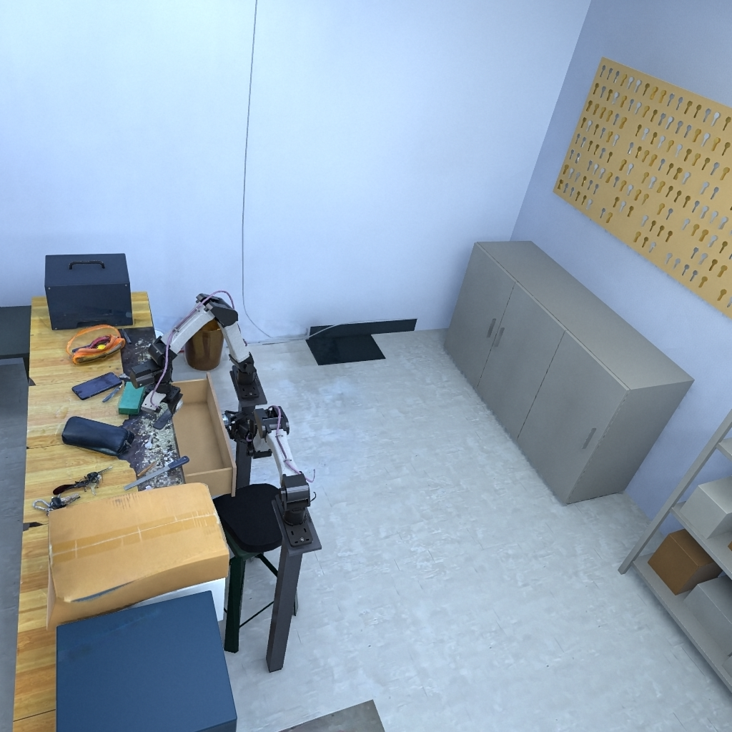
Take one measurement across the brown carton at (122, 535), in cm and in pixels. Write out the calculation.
Physical size ≈ 27.2 cm
Edges: (111, 496), (141, 601)
Size in pixels = √((141 - 111)² + (601 - 496)²) = 109 px
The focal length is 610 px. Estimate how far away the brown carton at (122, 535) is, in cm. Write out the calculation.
Depth = focal length · physical size / size in pixels = 610 · 27.2 / 109 = 152.2 cm
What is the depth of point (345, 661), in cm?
251.5
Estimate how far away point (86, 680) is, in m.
1.231
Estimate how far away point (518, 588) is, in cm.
293.8
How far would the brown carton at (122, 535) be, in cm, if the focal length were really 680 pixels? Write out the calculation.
Depth = focal length · physical size / size in pixels = 680 · 27.2 / 109 = 169.7 cm
